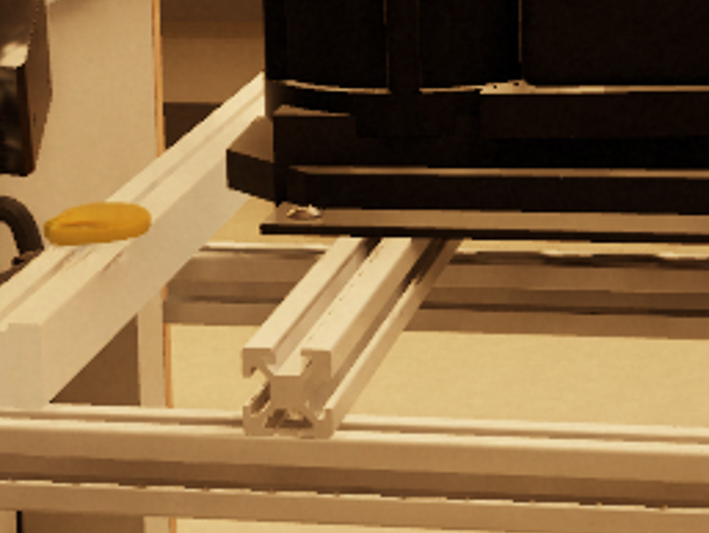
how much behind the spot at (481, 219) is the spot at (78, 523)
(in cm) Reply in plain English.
It's 31 cm farther away.
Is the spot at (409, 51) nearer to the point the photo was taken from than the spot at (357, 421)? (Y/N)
N
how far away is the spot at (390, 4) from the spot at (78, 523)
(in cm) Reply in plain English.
Close to 36 cm.
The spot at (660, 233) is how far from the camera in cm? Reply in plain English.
70 cm.
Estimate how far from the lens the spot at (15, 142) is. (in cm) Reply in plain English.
It's roughly 71 cm from the lens.
